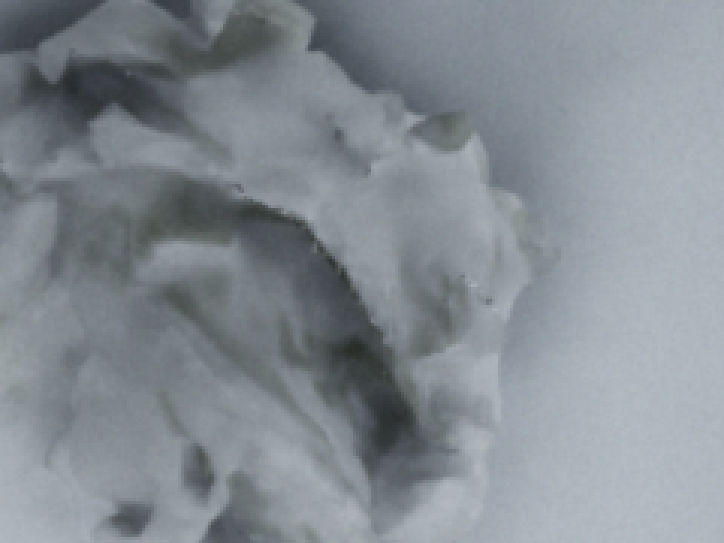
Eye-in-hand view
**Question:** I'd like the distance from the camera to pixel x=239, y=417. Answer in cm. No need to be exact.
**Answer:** 15cm

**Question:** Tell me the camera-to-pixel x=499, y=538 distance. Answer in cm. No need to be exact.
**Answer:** 20cm

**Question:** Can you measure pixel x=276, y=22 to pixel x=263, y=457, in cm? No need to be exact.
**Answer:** 4cm

